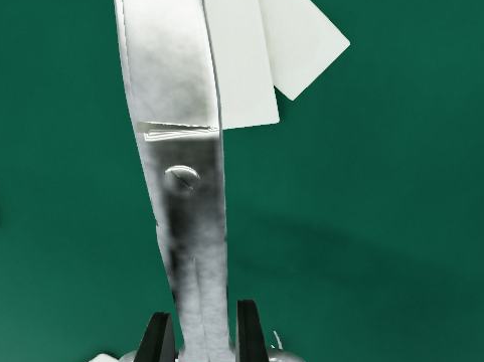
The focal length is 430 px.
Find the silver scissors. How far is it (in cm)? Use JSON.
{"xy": [179, 70], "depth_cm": 5.1}
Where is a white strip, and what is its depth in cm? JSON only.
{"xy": [300, 29], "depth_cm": 11.5}
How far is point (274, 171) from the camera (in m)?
0.143
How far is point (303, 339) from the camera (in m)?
0.191
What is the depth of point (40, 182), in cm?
16.3
